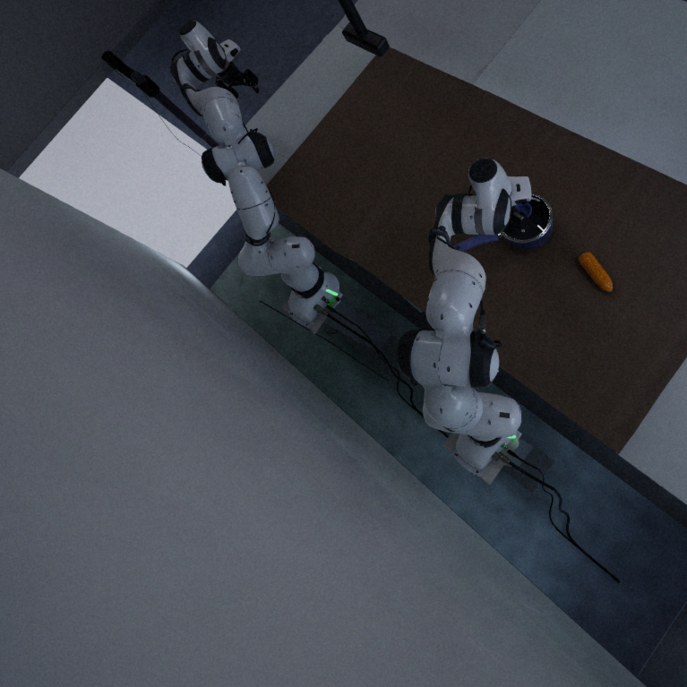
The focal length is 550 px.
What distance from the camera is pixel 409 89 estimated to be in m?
2.03

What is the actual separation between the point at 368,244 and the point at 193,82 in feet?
2.56

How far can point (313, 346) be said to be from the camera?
281.0 centimetres

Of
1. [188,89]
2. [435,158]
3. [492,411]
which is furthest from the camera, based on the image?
[435,158]

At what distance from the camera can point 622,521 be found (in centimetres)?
205.9

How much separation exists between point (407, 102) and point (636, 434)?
4.665 feet

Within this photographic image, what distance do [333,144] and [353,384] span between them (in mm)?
1118

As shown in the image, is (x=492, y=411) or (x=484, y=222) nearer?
(x=484, y=222)

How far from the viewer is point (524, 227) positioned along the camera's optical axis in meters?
1.46

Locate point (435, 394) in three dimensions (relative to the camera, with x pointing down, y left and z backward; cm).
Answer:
(10.6, -19.7, -117.1)

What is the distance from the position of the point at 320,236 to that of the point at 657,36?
1376 mm

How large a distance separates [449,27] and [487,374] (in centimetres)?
162.0

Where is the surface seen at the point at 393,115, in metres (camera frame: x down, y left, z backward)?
(-0.877, -0.190, -2.033)

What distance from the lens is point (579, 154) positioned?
1.68 meters

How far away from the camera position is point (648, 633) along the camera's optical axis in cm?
195.6

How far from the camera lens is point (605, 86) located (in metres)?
1.70

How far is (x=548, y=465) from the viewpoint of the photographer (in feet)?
7.27

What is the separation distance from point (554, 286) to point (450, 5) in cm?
128.0

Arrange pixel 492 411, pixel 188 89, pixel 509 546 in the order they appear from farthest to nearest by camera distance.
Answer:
pixel 509 546 > pixel 188 89 > pixel 492 411

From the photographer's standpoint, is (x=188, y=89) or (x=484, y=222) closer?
(x=484, y=222)

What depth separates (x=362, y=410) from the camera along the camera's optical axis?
262.0 centimetres

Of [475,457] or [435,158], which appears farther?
[435,158]

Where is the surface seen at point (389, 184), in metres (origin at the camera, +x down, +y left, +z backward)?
(-0.580, -0.167, -1.966)
